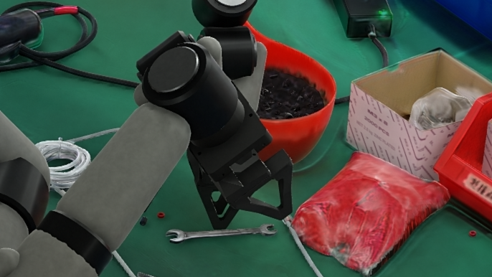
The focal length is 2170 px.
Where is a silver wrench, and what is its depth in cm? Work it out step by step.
Pixel: (194, 235)
Edge pixels: (177, 236), (277, 230)
Span in pixels = sqrt((277 - 177)^2 + (236 - 230)^2) = 100 px
Actual span ≈ 11.3 cm
Distance from the camera = focal length * actual span / span in pixels = 2170 * 11.3 / 100 = 245.2 cm
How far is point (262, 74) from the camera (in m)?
2.295
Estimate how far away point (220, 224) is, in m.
2.368
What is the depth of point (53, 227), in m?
1.730
